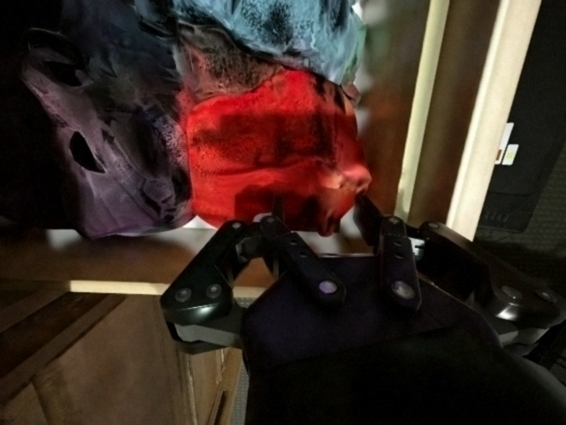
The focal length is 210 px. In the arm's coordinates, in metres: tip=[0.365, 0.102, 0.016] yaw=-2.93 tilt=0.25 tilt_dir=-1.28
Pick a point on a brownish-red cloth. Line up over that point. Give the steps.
Brownish-red cloth: at (209, 47)
Where the gripper would land: (309, 189)
Offset right in the image ≈ -0.100 m
Offset up in the image ≈ 0.130 m
Image right, in the arm's axes = (cos(yaw), sin(yaw)) = (cos(-2.93), sin(-2.93)) = (-0.978, -0.210)
Image up, in the arm's axes = (-sin(yaw), cos(yaw)) = (0.210, -0.978)
Move = offset right * image right + offset up * image up = -0.100 * (-0.978, -0.210) + 0.130 * (0.210, -0.978) = (0.125, -0.106) m
Goal = tip + move = (0.365, 0.102) + (0.125, -0.106) = (0.490, -0.004) m
Distance to move = sqrt(0.125^2 + (-0.106)^2) = 0.164 m
Lined up already (within 0.02 m)? 0.164 >= 0.02, so no
